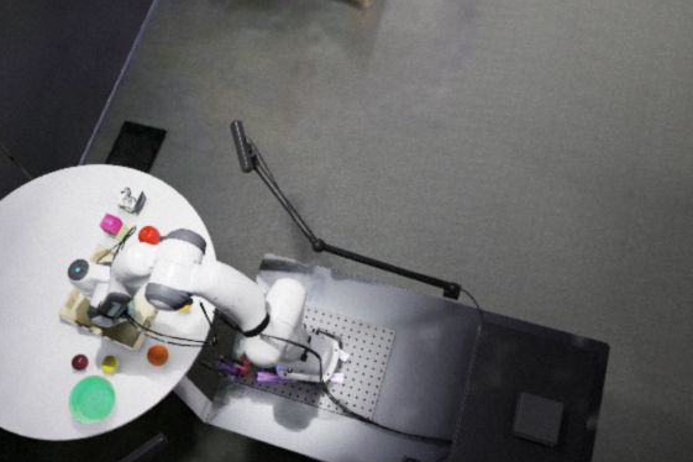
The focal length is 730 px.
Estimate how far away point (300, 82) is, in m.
3.696
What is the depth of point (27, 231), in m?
2.665
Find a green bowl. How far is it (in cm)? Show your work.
Location: (93, 404)
Edge pixels: (92, 375), (92, 423)
Apparent span = 423 - 375 = 48 px
Real span ≈ 15.0 cm
Distance from the camera = focal length * real span / apparent span = 730 * 15.0 / 48 = 228.1 cm
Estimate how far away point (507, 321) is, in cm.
232.8
